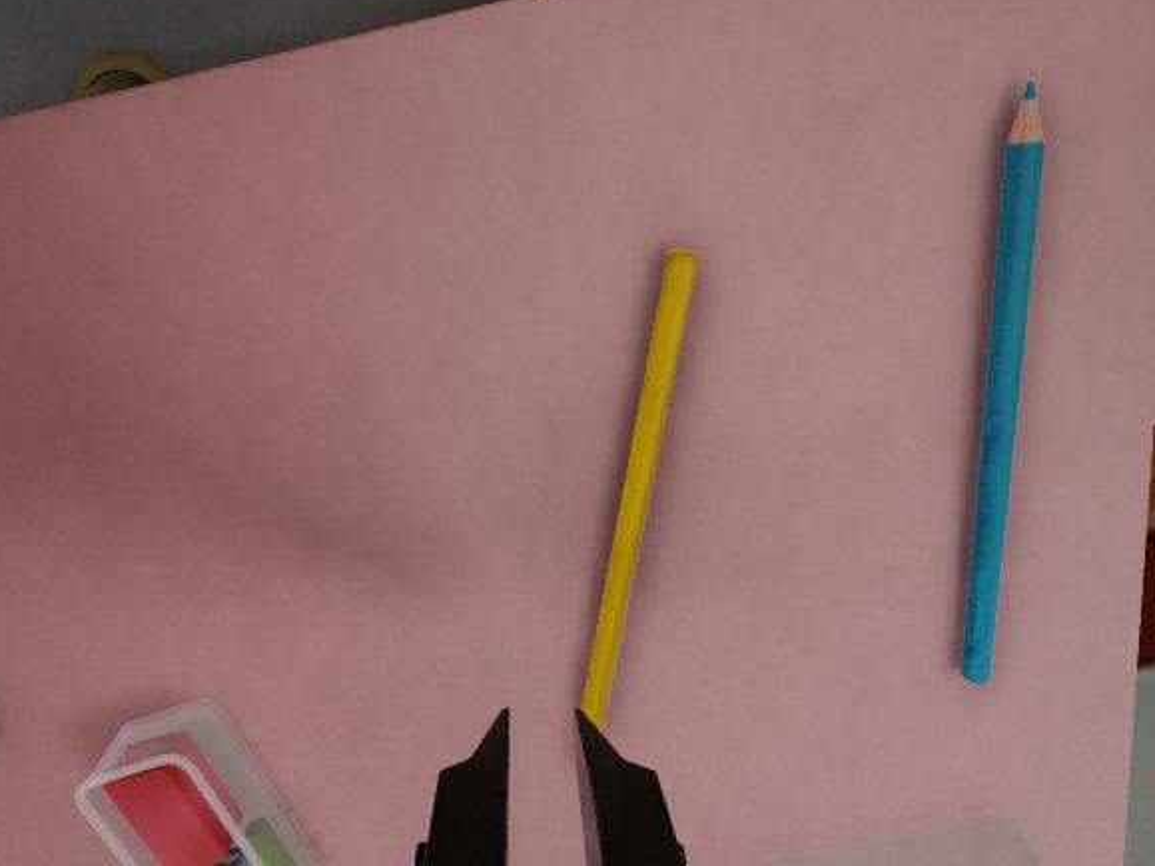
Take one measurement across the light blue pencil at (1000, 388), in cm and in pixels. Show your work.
Physical size ~ 16.3 cm
Opposite edges: (971, 682), (1031, 82)
Size in pixels = sqrt((1031 - 971)**2 + (682 - 82)**2) = 603 px
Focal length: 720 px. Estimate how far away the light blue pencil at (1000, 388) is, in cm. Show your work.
Depth = focal length * physical size / size in pixels = 720 * 16.3 / 603 = 19.5 cm
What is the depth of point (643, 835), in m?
0.116
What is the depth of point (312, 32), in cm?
37.5
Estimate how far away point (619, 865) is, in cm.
10.9
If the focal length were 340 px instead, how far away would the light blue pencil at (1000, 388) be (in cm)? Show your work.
Depth = focal length * physical size / size in pixels = 340 * 16.3 / 603 = 9.2 cm
